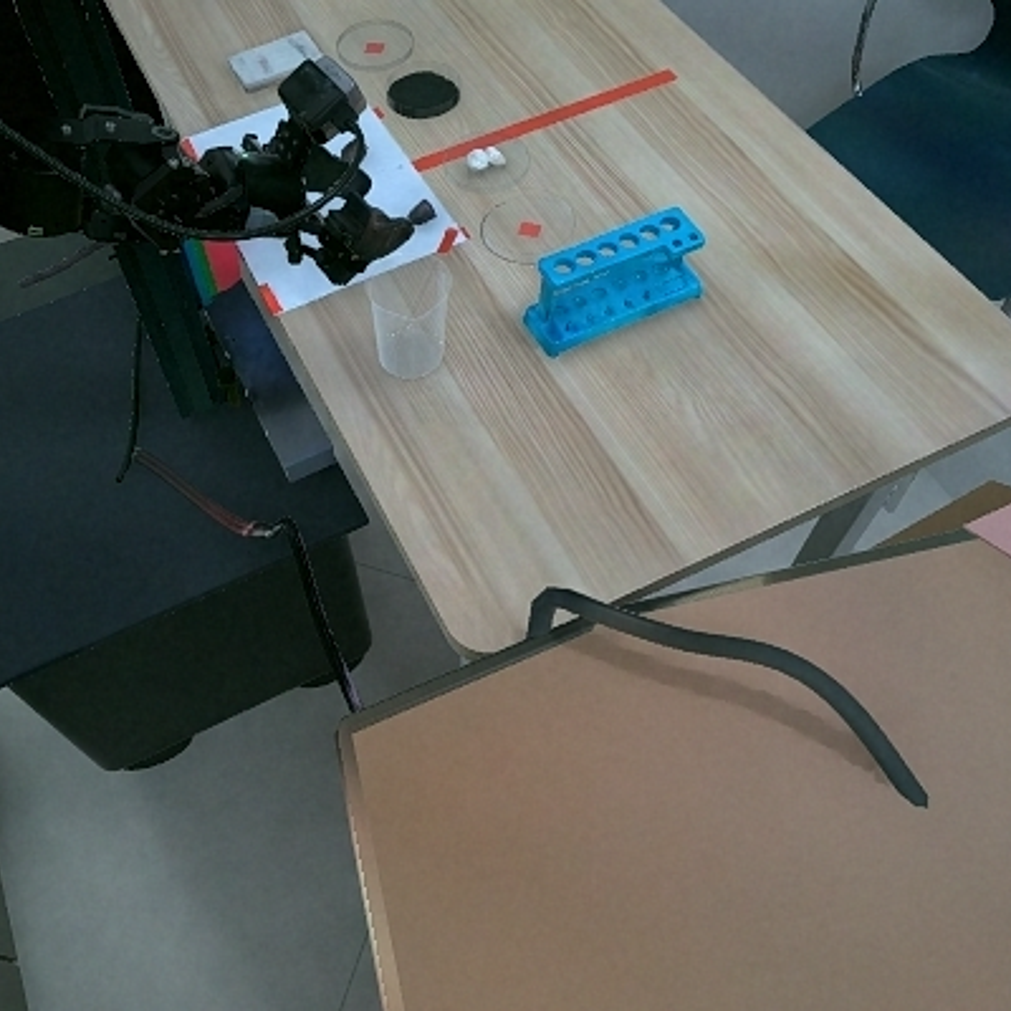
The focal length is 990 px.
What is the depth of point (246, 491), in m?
1.126
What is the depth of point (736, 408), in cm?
87.7
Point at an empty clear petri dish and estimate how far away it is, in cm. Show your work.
Pixel: (514, 238)
Edge pixels: (480, 226), (576, 226)
Size in pixels = 576 - 480 = 96 px
Physical size ≈ 9.7 cm
Depth = focal length * physical size / size in pixels = 990 * 9.7 / 96 = 100.0 cm
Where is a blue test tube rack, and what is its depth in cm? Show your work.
Pixel: (655, 281)
Edge pixels: (523, 318), (704, 242)
Size in pixels = sqrt((704 - 523)^2 + (318 - 242)^2) = 196 px
Physical size ≈ 17.4 cm
Depth = focal length * physical size / size in pixels = 990 * 17.4 / 196 = 87.9 cm
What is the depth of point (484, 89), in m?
1.129
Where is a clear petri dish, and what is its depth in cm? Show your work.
Pixel: (486, 183)
Edge pixels: (442, 163), (530, 163)
Size in pixels = 530 - 442 = 88 px
Physical size ≈ 9.5 cm
Depth = focal length * physical size / size in pixels = 990 * 9.5 / 88 = 106.9 cm
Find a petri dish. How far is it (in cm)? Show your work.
Pixel: (438, 82)
Edge pixels: (384, 90), (461, 90)
Size in pixels = 461 - 384 = 77 px
Physical size ≈ 8.9 cm
Depth = focal length * physical size / size in pixels = 990 * 8.9 / 77 = 114.4 cm
